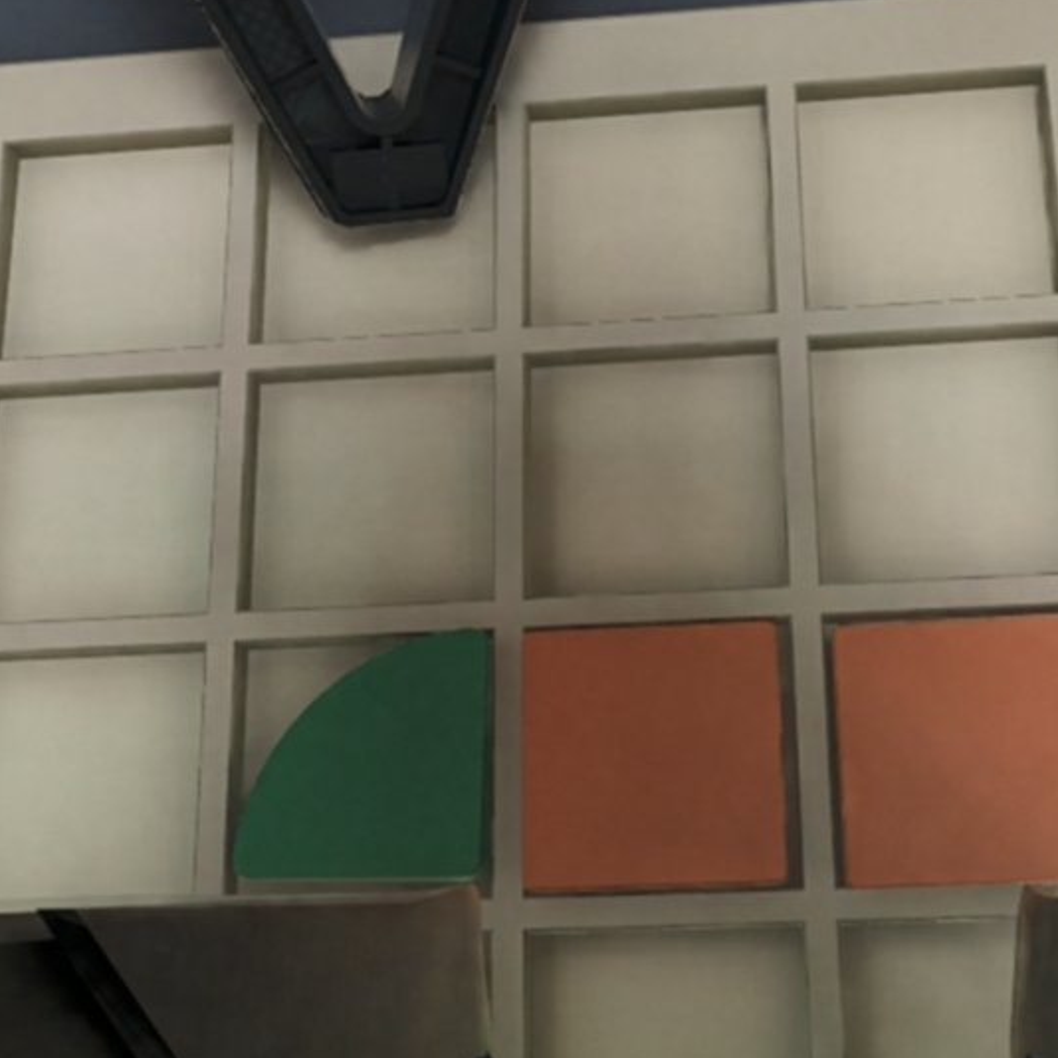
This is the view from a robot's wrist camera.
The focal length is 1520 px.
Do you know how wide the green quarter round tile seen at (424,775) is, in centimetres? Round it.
Probably around 2 cm.
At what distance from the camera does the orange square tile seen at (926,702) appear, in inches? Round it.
Around 6 in.
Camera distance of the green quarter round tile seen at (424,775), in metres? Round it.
It's 0.15 m away.
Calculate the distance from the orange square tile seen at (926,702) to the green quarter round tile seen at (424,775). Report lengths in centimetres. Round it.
Around 5 cm.
